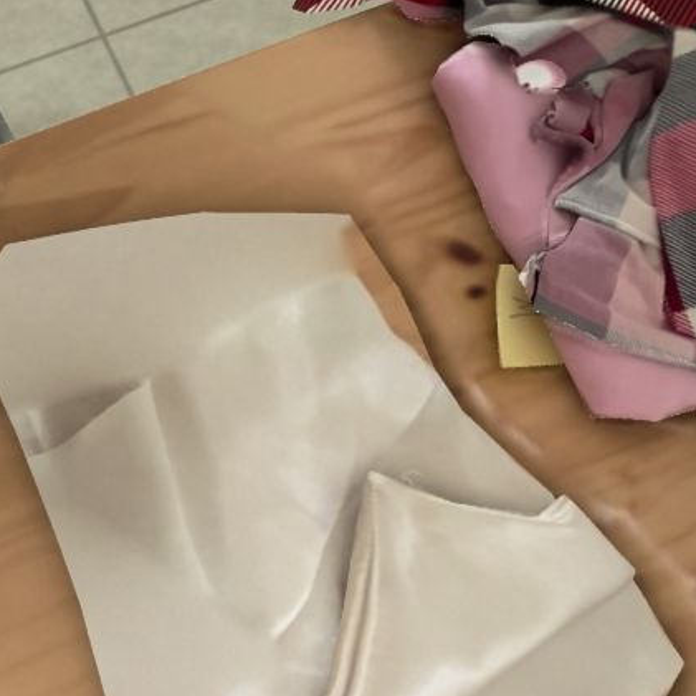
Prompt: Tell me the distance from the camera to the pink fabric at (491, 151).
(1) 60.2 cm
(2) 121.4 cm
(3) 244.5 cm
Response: 1

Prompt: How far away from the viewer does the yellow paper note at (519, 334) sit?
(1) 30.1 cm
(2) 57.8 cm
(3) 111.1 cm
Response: 2

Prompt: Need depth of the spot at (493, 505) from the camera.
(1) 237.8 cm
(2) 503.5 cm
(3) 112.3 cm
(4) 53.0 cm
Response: 4

